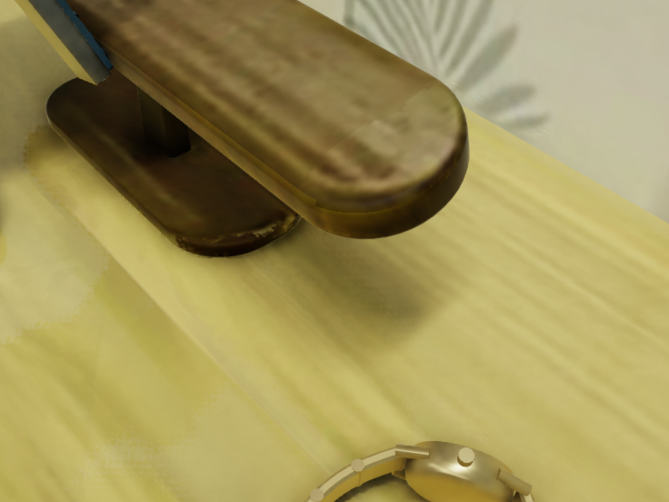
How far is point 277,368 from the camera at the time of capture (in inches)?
8.52

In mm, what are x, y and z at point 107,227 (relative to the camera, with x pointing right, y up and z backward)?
(-79, 8, -257)

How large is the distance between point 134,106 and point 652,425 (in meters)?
0.223

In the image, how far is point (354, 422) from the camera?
20.4 cm

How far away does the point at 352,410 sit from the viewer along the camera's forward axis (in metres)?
0.207

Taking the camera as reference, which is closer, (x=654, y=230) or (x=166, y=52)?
(x=166, y=52)

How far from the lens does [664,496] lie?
19.2 cm

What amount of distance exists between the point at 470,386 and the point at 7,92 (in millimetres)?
233

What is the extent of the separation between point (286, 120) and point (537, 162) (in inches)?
5.48

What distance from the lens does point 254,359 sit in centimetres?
21.9

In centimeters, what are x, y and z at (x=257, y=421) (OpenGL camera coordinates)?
(-2.1, -4.7, -20.3)

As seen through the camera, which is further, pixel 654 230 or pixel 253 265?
pixel 654 230

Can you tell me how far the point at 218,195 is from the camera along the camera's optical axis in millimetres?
262

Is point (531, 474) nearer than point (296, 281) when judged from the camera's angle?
Yes

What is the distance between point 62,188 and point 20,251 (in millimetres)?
34

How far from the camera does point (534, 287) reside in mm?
245

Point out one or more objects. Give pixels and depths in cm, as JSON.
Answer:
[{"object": "gold watch", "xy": [426, 472], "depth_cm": 17.5}]

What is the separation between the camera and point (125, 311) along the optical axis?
0.754 feet
